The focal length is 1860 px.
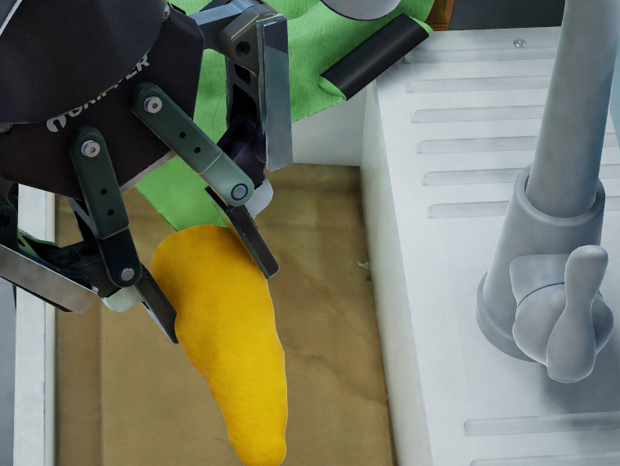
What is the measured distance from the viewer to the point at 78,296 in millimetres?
645

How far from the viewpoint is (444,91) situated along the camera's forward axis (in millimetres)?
834

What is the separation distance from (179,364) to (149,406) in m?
0.028

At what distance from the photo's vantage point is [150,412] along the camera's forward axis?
0.817 meters

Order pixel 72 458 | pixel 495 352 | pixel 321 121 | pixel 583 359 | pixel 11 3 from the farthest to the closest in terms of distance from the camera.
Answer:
pixel 321 121 → pixel 72 458 → pixel 495 352 → pixel 583 359 → pixel 11 3

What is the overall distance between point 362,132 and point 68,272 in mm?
291

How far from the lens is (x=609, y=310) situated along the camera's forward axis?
68.9 cm

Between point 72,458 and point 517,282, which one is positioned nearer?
point 517,282

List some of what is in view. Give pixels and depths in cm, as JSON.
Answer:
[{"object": "tap lever", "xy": [541, 324], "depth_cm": 68.2}]

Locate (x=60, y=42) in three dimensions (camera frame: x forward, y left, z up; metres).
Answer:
(0.569, 0.077, 0.058)

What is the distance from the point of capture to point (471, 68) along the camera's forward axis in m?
0.842

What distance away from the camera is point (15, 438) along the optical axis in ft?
2.361

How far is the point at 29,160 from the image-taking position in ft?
2.013

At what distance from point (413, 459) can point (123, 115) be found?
0.231 meters

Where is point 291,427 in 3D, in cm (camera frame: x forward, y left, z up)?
(82.6, 0.8, -8.6)

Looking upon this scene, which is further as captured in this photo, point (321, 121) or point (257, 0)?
point (321, 121)

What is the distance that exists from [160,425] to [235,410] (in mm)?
172

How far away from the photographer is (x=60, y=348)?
2.728ft
